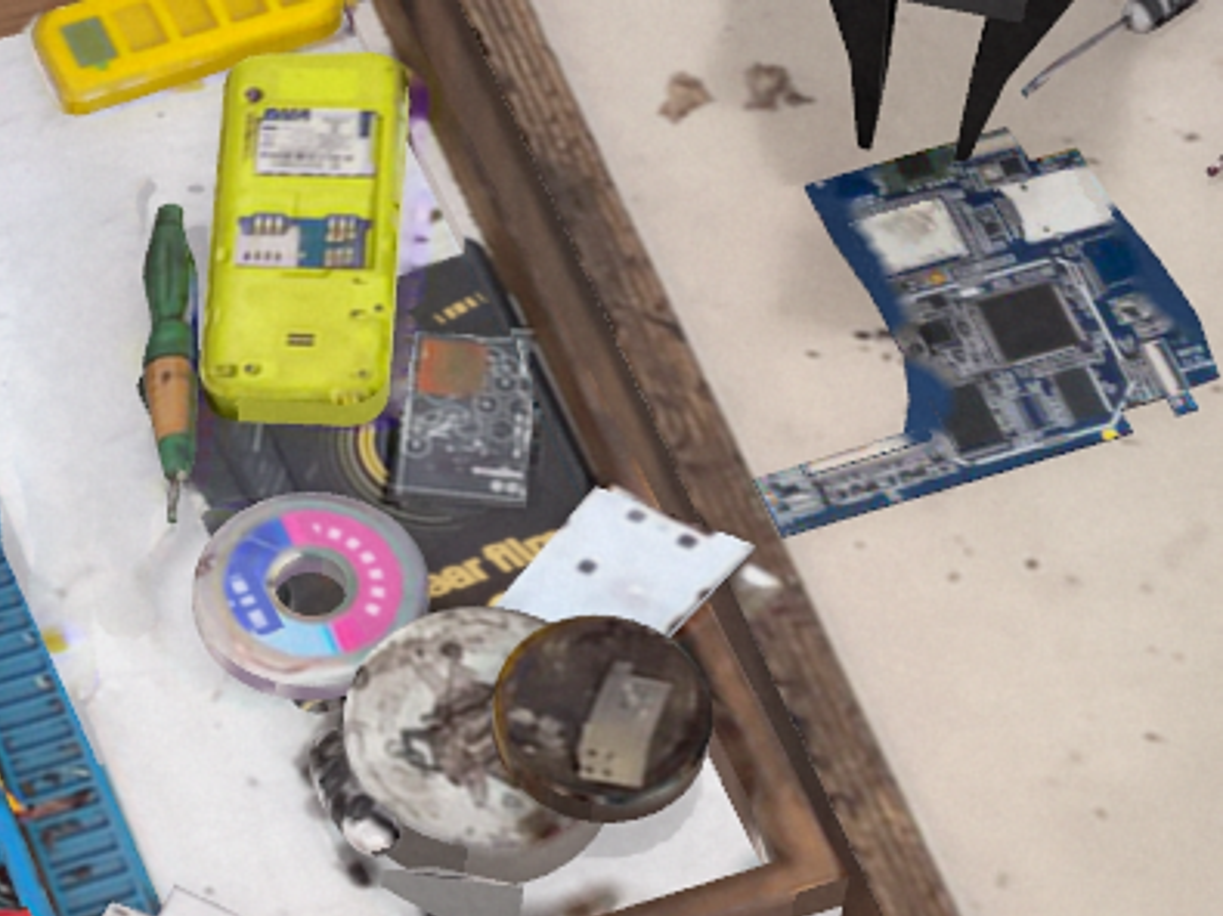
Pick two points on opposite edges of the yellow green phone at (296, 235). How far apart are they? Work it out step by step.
True size ≈ 4.8 cm
Edge pixels: (210, 230), (398, 243)
Size in pixels = √((398 − 210)² + (243 − 230)²) = 188 px
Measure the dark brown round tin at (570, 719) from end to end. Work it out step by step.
True size ≈ 5.2 cm
Edge pixels: (492, 719), (712, 719)
Size in pixels = 712 − 492 = 220 px
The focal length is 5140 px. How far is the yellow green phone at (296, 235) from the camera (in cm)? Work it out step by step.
Distance from the camera = focal length × true size / size in pixels = 5140 × 4.8 / 188 = 131.2 cm
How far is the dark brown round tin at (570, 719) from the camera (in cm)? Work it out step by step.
Distance from the camera = focal length × true size / size in pixels = 5140 × 5.2 / 220 = 121.5 cm
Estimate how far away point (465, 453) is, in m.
1.287
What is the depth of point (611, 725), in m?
1.213
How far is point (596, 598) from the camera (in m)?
1.258
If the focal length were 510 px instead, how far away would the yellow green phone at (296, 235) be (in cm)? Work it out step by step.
Distance from the camera = focal length × true size / size in pixels = 510 × 4.8 / 188 = 13.0 cm
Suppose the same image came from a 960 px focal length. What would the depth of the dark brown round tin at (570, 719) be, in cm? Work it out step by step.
Distance from the camera = focal length × true size / size in pixels = 960 × 5.2 / 220 = 22.7 cm
